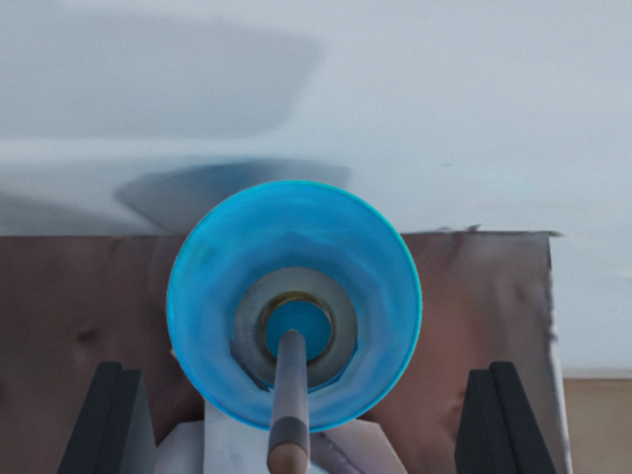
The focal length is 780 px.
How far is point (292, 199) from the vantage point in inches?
9.51

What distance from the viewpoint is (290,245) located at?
283 millimetres

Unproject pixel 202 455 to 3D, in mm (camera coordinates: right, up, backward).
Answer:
(-44, -85, -301)

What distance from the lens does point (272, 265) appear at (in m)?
0.296

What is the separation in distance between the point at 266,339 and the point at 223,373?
6.3 cm

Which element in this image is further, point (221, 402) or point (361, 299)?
point (361, 299)

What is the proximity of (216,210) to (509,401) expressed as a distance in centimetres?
12.9

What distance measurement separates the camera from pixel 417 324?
22.1 cm

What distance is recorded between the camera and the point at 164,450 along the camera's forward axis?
304 mm

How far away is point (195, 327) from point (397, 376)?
67mm

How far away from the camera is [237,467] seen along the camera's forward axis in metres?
0.292

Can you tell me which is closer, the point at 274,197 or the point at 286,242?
the point at 274,197

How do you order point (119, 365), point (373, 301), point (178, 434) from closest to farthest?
point (119, 365), point (373, 301), point (178, 434)

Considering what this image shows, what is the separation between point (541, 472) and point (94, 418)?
0.211ft

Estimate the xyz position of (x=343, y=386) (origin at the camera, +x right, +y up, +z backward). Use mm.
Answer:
(10, -54, -281)

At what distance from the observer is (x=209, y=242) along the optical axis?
24.0 cm

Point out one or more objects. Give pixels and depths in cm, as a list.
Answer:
- tape roll (260, 297): 29.1 cm
- pen (288, 394): 20.9 cm

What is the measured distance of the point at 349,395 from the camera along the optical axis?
0.247 meters
